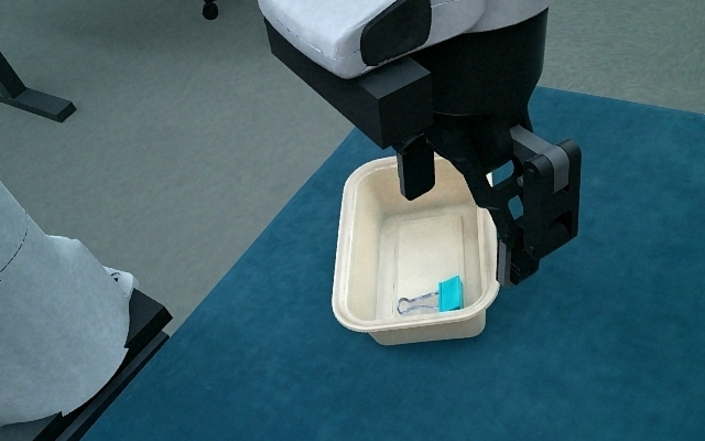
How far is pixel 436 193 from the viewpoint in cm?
69.7

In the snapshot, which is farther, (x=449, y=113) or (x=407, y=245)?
(x=407, y=245)

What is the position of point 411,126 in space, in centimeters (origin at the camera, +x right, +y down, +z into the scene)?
(2.3, -3.7, 31.1)

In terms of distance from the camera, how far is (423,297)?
63.0 centimetres

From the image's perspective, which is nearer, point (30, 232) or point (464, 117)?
point (464, 117)

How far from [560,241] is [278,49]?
0.162 m

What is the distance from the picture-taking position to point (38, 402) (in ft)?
2.099

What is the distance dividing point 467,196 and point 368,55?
413 millimetres

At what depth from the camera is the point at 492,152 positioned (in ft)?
1.215

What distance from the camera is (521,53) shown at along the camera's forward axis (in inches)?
13.24

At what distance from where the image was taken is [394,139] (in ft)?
1.017

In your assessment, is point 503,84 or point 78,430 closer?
point 503,84

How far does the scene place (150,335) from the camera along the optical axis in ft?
2.280

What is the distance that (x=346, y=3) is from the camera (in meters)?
0.291

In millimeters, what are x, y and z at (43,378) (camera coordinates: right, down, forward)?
(-248, 127, 630)

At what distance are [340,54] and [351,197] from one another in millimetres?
389

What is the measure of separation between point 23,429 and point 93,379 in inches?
2.66
